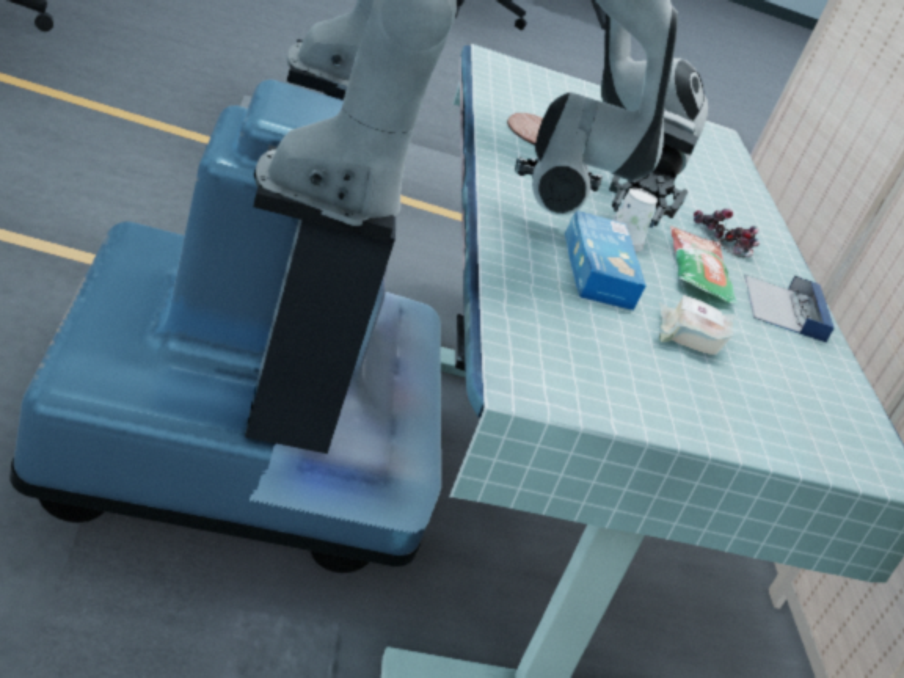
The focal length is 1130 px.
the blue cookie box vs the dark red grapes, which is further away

the dark red grapes

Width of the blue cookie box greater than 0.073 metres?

yes

